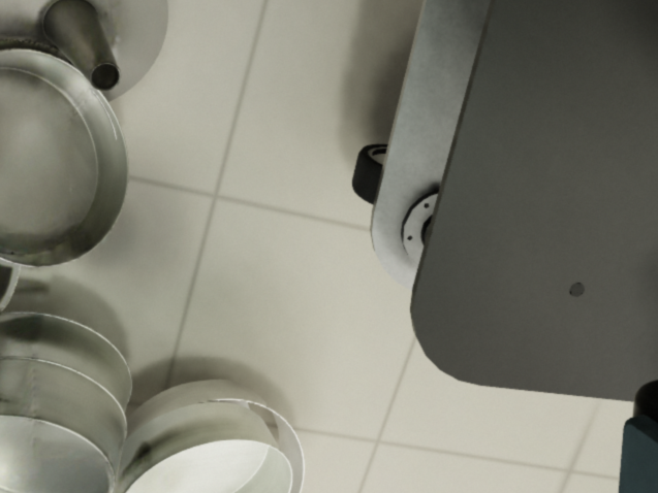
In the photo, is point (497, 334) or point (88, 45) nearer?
point (497, 334)

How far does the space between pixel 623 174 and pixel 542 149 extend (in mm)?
74

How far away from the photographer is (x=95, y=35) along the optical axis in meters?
0.862

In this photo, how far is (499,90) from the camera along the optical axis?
0.677 meters

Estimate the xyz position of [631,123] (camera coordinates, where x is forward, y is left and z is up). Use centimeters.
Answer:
(70.4, -23.4, 9.6)

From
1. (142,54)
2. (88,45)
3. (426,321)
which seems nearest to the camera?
(426,321)

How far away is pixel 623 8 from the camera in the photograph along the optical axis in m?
0.666

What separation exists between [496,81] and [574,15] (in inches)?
2.88

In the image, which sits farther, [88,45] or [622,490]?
[88,45]

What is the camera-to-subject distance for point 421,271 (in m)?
0.728

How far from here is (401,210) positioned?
895 millimetres

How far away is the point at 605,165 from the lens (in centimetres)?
71.5

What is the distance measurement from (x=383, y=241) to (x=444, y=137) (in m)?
0.119

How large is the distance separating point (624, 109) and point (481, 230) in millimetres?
143

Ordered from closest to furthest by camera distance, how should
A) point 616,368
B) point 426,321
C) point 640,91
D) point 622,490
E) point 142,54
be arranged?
point 622,490, point 640,91, point 426,321, point 616,368, point 142,54

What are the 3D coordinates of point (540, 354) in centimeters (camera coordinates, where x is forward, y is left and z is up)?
(77.7, -18.1, -9.2)

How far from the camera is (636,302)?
77.1 cm

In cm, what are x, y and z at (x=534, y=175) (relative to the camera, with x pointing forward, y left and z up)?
(70.9, -16.0, 5.5)

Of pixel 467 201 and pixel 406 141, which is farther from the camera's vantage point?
pixel 406 141

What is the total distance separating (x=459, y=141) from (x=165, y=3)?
0.415 m

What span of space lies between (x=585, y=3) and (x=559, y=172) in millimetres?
130

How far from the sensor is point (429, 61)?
2.753ft

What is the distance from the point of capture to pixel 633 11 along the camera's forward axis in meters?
0.668
